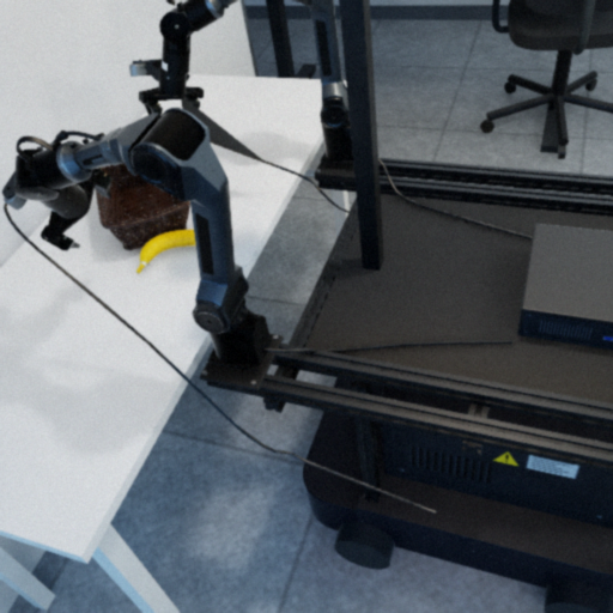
distance from the spot at (271,11) to the yellow banana at (175,241) is roughly 2.04 meters
Taking depth into account, the spot at (436,283) and the spot at (513,556) are 0.61 meters apart.
The spot at (24,332) has a depth from the camera of 1.24 meters.
Measured point to point, the spot at (93,545) and the spot at (412,147) are 2.33 meters apart.
From the viewpoint, the yellow banana at (175,241) is farther than the spot at (93,545) by approximately 0.41 meters.
The spot at (271,11) is at a depth of 2.95 meters.
